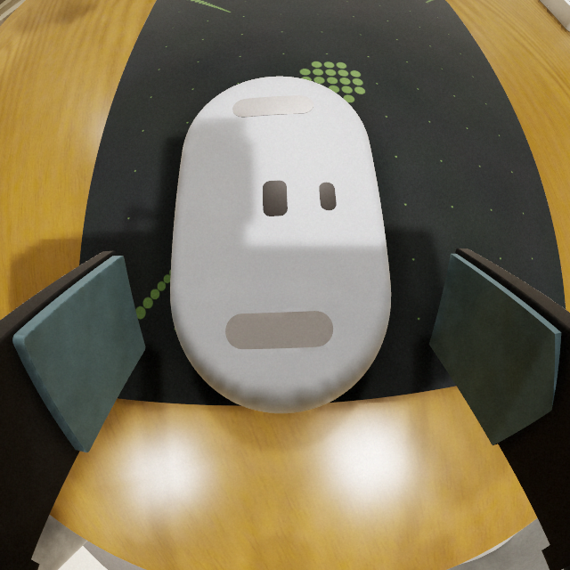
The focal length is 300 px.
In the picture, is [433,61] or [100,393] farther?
[433,61]

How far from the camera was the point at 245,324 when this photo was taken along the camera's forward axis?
2.56 inches

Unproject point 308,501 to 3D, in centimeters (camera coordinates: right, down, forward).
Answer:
(0.8, 7.6, 8.5)

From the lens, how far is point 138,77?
0.11 m

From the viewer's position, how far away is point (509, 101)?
0.10 metres

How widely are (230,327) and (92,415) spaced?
0.04 metres

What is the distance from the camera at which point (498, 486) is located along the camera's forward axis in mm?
83

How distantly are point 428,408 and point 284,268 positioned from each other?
0.07 m

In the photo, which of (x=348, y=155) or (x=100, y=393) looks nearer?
(x=100, y=393)

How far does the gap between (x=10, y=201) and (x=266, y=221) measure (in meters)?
0.14

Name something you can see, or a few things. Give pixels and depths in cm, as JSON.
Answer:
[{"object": "white computer mouse", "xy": [290, 150], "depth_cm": 7.3}]

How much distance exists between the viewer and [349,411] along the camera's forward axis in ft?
0.29

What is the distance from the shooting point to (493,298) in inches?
1.97

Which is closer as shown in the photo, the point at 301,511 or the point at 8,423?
the point at 8,423

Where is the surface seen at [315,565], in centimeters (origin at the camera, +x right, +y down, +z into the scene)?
(1.2, 11.2, 8.0)

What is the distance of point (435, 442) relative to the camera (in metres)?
0.09

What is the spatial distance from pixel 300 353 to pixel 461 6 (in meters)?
0.27

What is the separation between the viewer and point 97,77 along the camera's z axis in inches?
4.39
